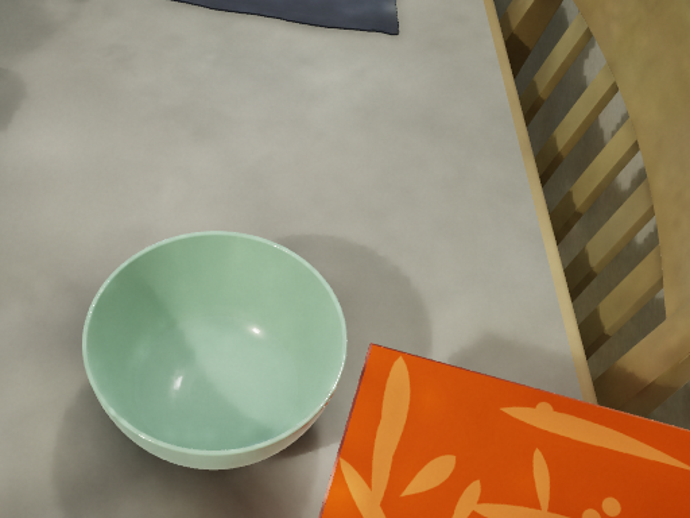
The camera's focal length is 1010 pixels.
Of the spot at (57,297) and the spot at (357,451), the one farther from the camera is the spot at (57,297).
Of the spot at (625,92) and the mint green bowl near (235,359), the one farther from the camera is the spot at (625,92).
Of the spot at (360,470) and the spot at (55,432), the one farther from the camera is the spot at (55,432).
